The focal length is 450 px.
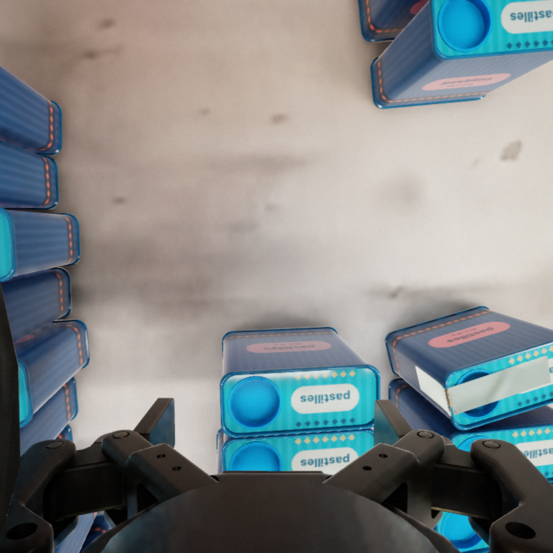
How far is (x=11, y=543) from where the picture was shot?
9.3 cm

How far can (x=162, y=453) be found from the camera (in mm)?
124

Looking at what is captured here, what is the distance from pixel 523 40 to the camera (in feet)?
0.726

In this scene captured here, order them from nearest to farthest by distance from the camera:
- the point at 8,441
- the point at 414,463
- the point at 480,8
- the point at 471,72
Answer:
the point at 8,441 < the point at 414,463 < the point at 480,8 < the point at 471,72

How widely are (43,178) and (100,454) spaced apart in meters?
0.189

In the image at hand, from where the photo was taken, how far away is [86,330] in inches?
11.83

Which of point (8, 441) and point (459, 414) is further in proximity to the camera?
point (459, 414)

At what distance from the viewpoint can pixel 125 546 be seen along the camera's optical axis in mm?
65

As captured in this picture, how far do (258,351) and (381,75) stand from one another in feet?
0.626

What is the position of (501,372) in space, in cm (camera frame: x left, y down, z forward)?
(-11.9, 5.1, 23.8)

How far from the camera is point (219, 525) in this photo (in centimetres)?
6.1

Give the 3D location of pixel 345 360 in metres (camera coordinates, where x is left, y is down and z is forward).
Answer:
(-0.037, 0.045, 0.242)

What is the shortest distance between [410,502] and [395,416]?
48mm

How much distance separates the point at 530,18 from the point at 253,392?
231mm

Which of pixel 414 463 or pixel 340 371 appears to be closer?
pixel 414 463

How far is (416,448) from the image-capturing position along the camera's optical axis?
0.448 ft

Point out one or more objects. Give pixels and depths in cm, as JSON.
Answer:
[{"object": "candy tin", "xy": [451, 358], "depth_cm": 25.5}]

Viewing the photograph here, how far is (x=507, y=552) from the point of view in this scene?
0.309 feet
